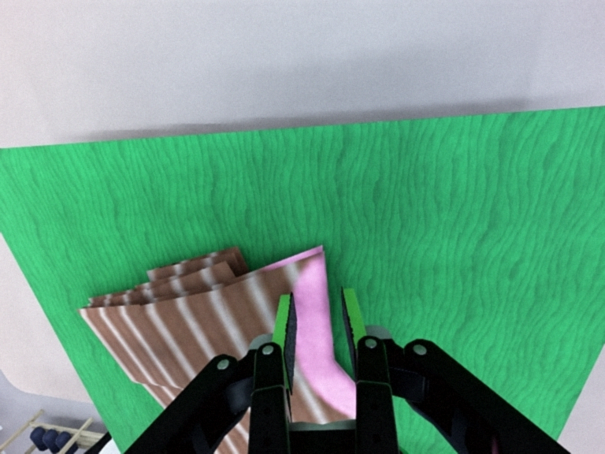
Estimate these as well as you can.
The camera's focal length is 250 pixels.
Need the closer of the point at (315,217) and the point at (57,344) to the camera. point at (315,217)
distance the point at (532,285) and the point at (301,388)
Answer in mm. Digits only. 166
How far is the point at (281,189) from where the picture was taken in mm? Digits only. 153
What's the camera depth reading for the point at (94,337) in mm? Digits only. 241
Depth reading at the point at (301,388) in mm? Digits only. 189
Checking: how far is the point at (532,285) from my camera right now in mm? Digits only. 147
How far away from the viewer does the point at (346,242) sit in mm? Digits only. 158
